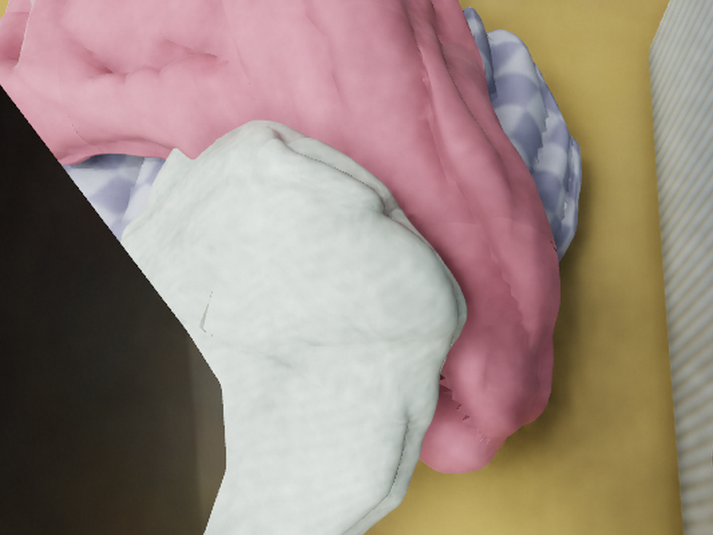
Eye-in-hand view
what depth is point (511, 182) at
(in inches) Leave out the unit.
9.2
Distance of point (692, 480) from the lens (inches)? Leave out the unit.
10.0
Which of these two is further from the camera: point (483, 179), point (86, 451)?
point (483, 179)
What is the distance between the camera and point (701, 264) (inches)? Leave out the unit.
10.1
Estimate the distance between the camera and point (181, 118). (in inches) Leave out the unit.
9.8
Camera-to-point (368, 213) range (inches)? Leave out the unit.
8.2
